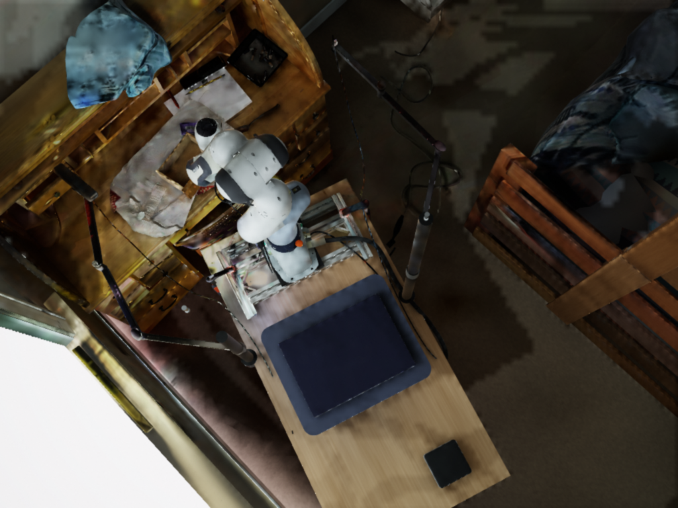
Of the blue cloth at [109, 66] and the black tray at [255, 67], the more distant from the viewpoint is the black tray.
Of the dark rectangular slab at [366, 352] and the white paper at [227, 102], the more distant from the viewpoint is the white paper.
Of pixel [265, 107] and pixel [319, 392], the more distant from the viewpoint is pixel [265, 107].
